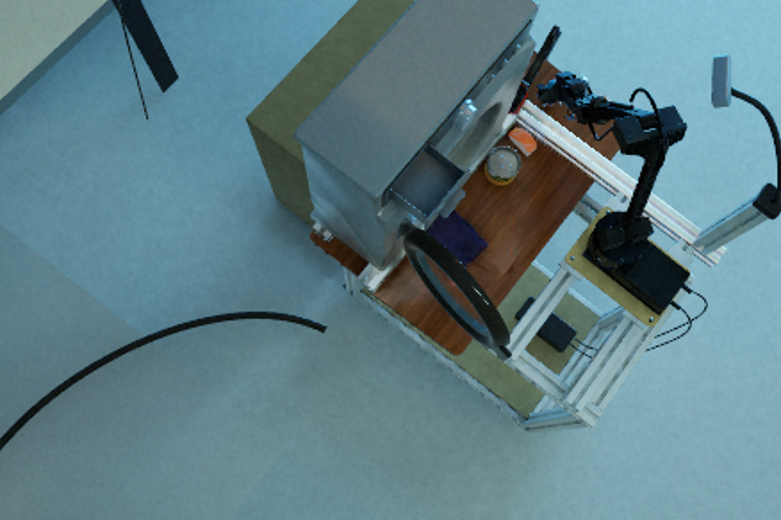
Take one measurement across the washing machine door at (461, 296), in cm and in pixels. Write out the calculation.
Real size ≈ 24.9 cm
Opposite edges: (404, 232), (507, 347)
Apparent size = √((507 - 404)² + (347 - 232)²) = 154 px
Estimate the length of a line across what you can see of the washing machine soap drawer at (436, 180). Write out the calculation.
Real size ≈ 9.8 cm
Opposite edges: (409, 213), (453, 162)
Apparent size = √((453 - 409)² + (213 - 162)²) = 67 px
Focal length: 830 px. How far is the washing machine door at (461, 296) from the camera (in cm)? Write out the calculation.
Distance from the camera = focal length × real size / apparent size = 830 × 24.9 / 154 = 134.2 cm
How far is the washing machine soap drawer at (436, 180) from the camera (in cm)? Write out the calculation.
Distance from the camera = focal length × real size / apparent size = 830 × 9.8 / 67 = 121.4 cm
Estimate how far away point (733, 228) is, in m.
1.524
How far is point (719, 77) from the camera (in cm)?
132.9
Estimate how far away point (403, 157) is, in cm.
113.0
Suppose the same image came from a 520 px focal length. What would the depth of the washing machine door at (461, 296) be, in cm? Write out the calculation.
Distance from the camera = focal length × real size / apparent size = 520 × 24.9 / 154 = 84.1 cm
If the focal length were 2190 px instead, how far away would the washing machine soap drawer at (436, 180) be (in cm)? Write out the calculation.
Distance from the camera = focal length × real size / apparent size = 2190 × 9.8 / 67 = 320.3 cm
